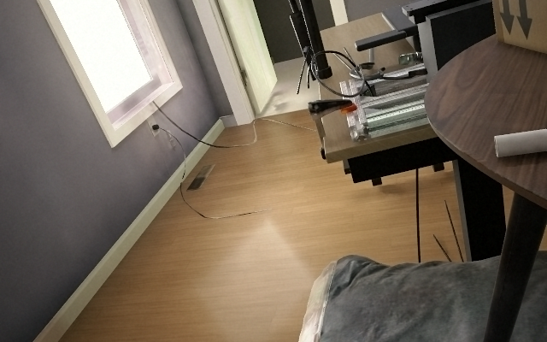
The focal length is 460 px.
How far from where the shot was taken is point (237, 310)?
171.2 cm

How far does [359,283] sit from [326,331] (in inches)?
5.30

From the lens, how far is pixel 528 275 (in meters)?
0.442

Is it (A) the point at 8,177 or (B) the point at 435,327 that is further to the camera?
(A) the point at 8,177

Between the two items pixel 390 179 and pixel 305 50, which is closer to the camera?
pixel 305 50

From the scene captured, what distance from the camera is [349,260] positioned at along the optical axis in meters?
1.073

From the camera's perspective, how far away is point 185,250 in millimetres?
2176

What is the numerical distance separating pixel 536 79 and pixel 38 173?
1913 millimetres

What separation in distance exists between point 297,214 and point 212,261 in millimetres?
451

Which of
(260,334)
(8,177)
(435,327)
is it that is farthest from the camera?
(8,177)

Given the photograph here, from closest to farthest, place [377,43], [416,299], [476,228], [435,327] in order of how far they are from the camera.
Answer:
[435,327], [416,299], [476,228], [377,43]

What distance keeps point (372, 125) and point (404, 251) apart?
956 millimetres

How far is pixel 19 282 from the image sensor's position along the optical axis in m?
1.758

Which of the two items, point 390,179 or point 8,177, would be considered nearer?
point 8,177

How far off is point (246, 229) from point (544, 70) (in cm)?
181.1

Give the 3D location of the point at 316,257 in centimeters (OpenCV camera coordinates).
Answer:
(17.3, 34.8, 184.4)

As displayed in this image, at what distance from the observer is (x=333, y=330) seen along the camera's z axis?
905mm

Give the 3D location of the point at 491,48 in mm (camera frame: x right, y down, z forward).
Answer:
(267, -150, 562)

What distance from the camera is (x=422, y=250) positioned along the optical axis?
1696 mm

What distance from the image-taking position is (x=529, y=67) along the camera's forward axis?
1.549 ft

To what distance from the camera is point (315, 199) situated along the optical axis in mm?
2230

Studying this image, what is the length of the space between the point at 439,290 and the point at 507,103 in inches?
22.41

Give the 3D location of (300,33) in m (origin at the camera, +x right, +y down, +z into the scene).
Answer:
(0.125, -0.636, 2.131)
